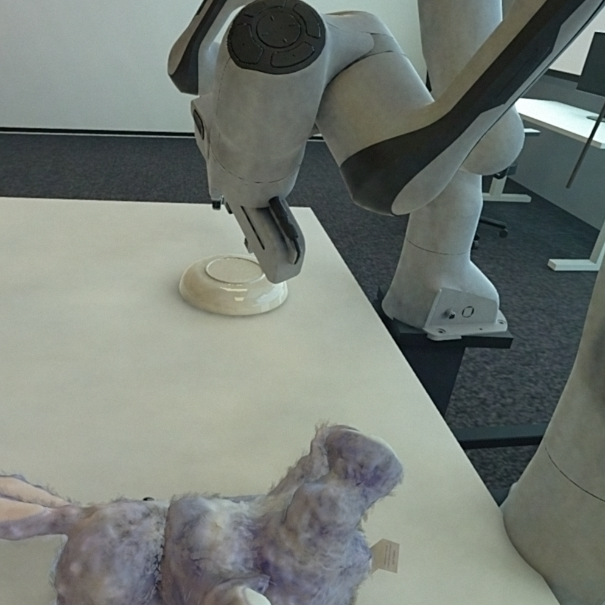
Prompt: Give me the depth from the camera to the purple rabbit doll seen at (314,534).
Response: about 37.1 centimetres

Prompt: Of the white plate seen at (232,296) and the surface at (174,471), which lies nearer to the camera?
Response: the surface at (174,471)

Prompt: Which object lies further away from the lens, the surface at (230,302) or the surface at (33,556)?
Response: the surface at (230,302)

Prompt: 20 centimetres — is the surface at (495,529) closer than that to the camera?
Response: nope

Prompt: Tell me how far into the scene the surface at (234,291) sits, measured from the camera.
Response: about 83.5 centimetres

